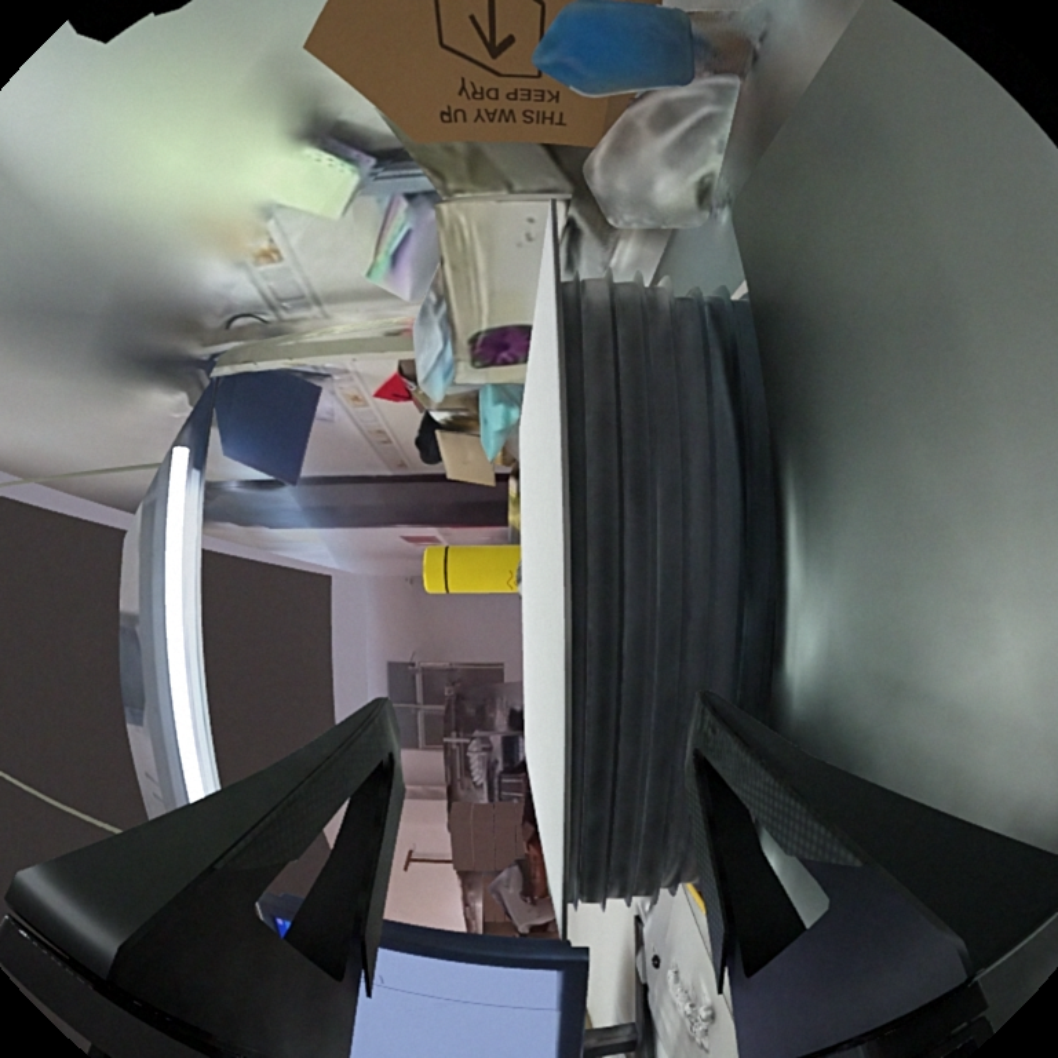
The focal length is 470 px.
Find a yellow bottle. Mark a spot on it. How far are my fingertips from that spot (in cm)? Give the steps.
Where the fingertips would meet: pixel (540, 726), depth: about 9.3 cm
Yellow bottle: pixel (470, 573), depth: about 58.4 cm
Ahead = object depth - fingertip depth = 58.4 - 9.3 = 49.1 cm
Right of the fingertips: about -7.5 cm
Down from the fingertips: about 1.5 cm
Straight-line distance = sqrt(ahead^2 + right^2 + down^2) = sqrt(49.1^2 + (-7.5)^2 + 1.5^2) = 49.7 cm
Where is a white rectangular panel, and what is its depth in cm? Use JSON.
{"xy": [557, 459], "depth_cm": 10.4}
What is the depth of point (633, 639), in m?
0.123
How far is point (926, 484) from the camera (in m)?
0.059
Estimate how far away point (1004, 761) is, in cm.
3.6
